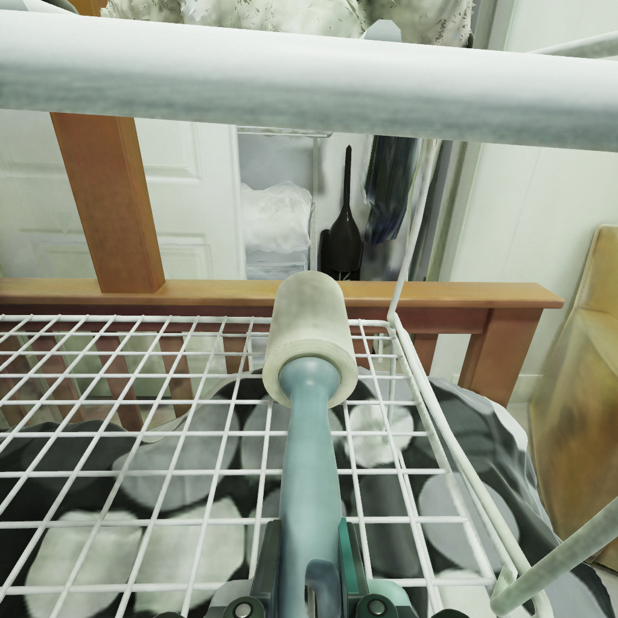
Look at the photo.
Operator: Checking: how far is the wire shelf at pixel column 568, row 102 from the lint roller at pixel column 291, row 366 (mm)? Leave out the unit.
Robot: 187
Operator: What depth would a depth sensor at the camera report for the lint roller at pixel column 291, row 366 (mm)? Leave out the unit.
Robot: 202
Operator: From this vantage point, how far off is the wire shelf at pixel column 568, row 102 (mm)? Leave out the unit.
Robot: 24
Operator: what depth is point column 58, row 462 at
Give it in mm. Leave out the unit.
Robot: 337
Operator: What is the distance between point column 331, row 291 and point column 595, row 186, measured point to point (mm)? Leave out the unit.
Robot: 1439
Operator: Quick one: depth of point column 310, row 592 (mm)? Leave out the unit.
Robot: 147
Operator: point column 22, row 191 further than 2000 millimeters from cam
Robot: No
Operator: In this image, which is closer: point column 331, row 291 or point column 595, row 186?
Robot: point column 331, row 291
